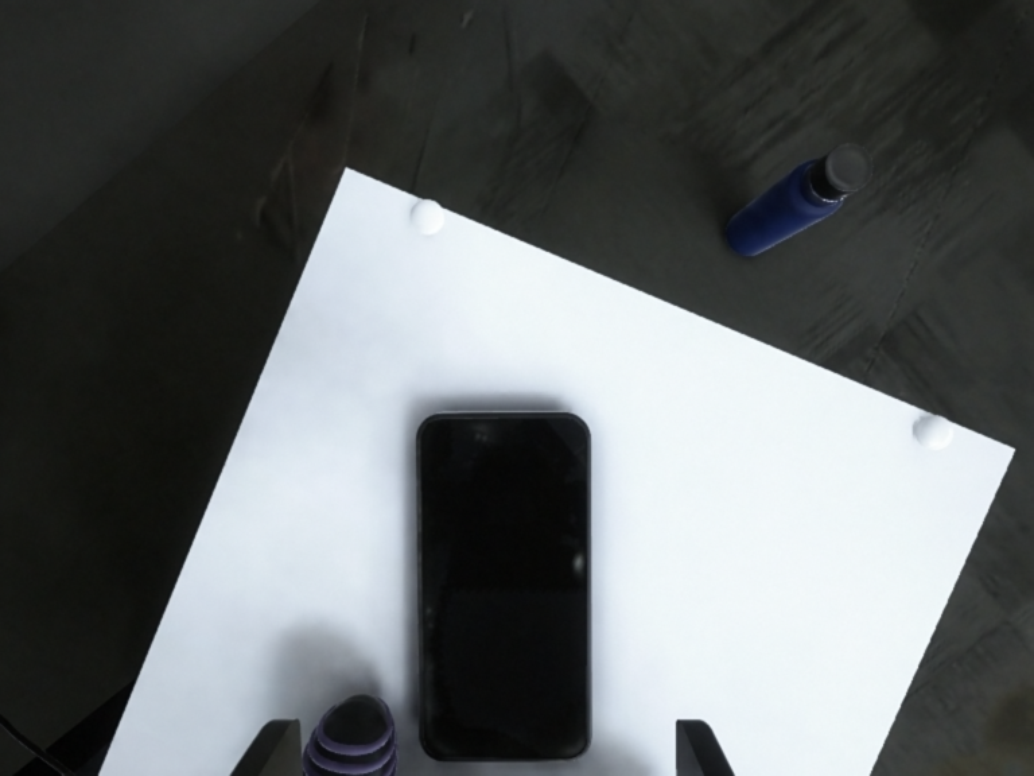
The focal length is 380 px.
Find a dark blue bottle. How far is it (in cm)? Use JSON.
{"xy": [838, 167], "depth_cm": 52.2}
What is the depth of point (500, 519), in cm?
14.5
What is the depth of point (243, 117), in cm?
76.2
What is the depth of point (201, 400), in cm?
77.0
